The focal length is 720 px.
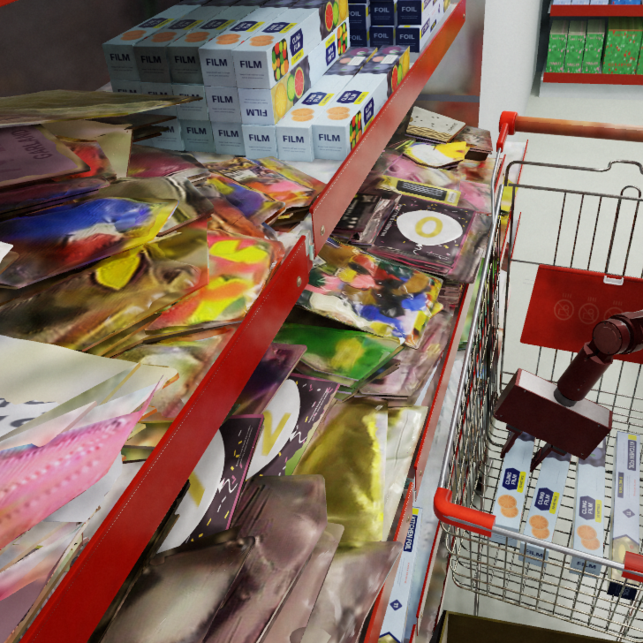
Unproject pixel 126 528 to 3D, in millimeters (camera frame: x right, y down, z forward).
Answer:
(-117, 124, 431)

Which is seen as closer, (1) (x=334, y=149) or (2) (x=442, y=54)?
(1) (x=334, y=149)

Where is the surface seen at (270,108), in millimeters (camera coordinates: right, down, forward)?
(-60, -253, 849)

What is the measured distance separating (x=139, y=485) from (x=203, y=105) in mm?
570

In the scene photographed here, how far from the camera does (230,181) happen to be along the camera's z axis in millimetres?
746

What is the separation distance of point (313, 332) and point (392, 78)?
37.9 centimetres

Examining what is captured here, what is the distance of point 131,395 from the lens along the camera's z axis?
401 mm

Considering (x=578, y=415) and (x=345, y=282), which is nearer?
(x=345, y=282)

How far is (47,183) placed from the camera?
2.135 feet

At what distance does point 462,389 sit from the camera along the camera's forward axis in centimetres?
103.8

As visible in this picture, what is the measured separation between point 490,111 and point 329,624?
1.636 metres

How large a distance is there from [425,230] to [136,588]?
0.779 m

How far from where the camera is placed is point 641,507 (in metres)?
1.658

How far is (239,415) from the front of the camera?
2.625 feet

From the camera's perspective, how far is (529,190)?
2973 millimetres

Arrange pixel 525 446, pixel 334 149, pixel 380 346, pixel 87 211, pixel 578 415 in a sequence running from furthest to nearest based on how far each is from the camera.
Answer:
1. pixel 525 446
2. pixel 578 415
3. pixel 380 346
4. pixel 334 149
5. pixel 87 211

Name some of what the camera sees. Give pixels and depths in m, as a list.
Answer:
- shopping cart [562, 313]: 1.310 m
- pink packet [22, 476]: 0.365 m

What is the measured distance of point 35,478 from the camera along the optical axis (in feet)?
1.193
